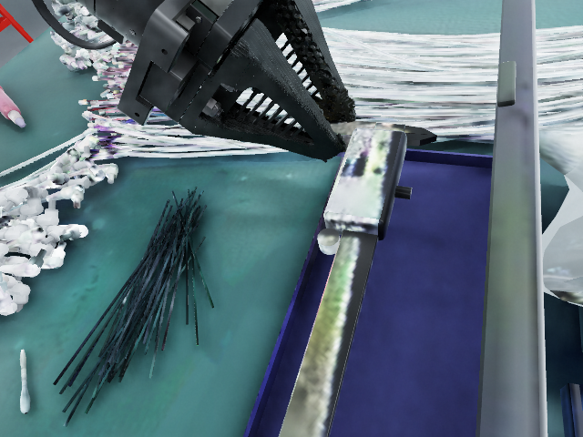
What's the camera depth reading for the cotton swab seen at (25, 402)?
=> 20.9 cm
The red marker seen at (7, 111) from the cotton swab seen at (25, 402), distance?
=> 30.7 cm
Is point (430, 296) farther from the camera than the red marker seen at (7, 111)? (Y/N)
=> N
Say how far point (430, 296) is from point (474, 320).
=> 2.3 cm
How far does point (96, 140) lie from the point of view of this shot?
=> 32.1 cm
